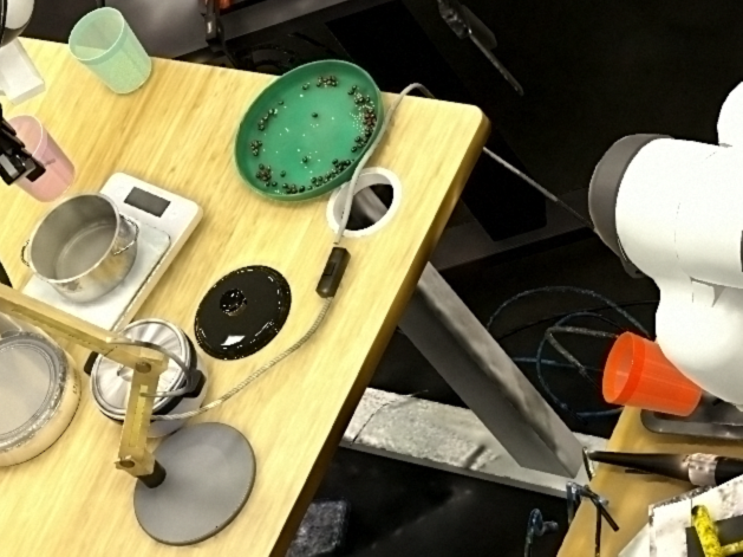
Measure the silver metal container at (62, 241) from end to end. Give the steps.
Actual size ≈ 11.4 cm
Edge pixels: (48, 283), (118, 210)
Size in the image = √((118 - 48)² + (283 - 210)²) = 101 px
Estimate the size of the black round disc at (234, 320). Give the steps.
Actual size ≈ 12.0 cm
Edge pixels: (204, 351), (280, 274)
Size in the image = √((280 - 204)² + (351 - 274)²) = 108 px
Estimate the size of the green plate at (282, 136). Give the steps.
Actual size ≈ 19.0 cm
Edge pixels: (265, 197), (350, 62)
Size in the image = √((350 - 265)² + (197 - 62)²) = 160 px
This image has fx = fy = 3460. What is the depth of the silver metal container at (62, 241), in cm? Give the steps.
Distance from the camera = focal length × actual size / size in the image = 3460 × 11.4 / 101 = 390.5 cm
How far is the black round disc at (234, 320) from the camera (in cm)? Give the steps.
Distance from the camera = focal length × actual size / size in the image = 3460 × 12.0 / 108 = 384.4 cm
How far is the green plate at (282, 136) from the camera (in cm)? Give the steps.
Distance from the camera = focal length × actual size / size in the image = 3460 × 19.0 / 160 = 410.9 cm
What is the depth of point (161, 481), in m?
3.73
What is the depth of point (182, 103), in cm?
405.4
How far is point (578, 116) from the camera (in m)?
4.81
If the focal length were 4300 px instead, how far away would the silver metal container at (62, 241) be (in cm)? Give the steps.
Distance from the camera = focal length × actual size / size in the image = 4300 × 11.4 / 101 = 485.3 cm
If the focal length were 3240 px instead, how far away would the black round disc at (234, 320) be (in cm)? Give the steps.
Distance from the camera = focal length × actual size / size in the image = 3240 × 12.0 / 108 = 360.0 cm
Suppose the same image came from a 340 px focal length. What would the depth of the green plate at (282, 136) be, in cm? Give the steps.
Distance from the camera = focal length × actual size / size in the image = 340 × 19.0 / 160 = 40.4 cm
